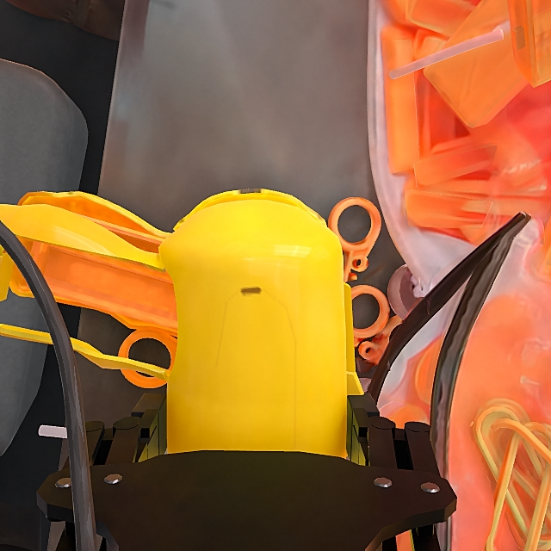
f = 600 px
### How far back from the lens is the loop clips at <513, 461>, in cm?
approx. 21.7 cm

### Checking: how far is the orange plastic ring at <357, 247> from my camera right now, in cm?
approx. 26.5 cm

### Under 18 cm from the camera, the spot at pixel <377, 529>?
yes

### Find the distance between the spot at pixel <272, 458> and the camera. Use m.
approx. 0.144 m

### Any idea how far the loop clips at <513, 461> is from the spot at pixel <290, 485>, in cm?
approx. 12.2 cm

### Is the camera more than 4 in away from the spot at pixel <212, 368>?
yes

